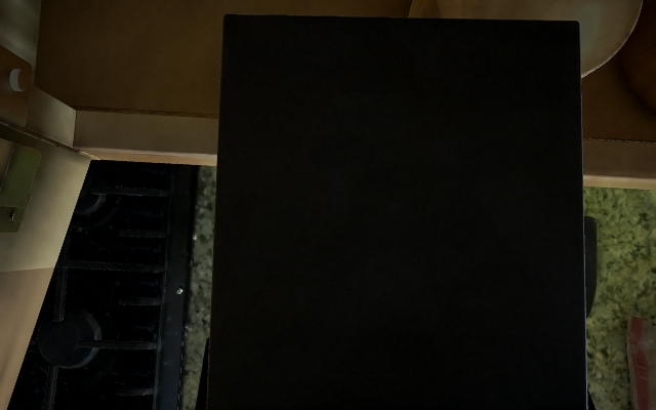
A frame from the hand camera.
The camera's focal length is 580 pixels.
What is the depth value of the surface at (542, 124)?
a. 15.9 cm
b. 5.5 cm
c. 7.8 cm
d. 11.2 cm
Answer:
d
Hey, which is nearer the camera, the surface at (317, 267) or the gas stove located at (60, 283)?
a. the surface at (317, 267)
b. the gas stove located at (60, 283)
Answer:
a
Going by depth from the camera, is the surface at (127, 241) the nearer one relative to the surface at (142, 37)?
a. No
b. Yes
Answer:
a
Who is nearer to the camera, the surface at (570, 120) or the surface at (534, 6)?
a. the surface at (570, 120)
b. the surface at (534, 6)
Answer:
a
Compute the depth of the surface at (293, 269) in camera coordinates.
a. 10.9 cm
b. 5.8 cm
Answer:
a
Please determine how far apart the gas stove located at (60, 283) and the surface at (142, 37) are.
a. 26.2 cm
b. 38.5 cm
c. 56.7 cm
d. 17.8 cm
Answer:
c
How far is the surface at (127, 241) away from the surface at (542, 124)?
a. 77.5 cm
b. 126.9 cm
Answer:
a
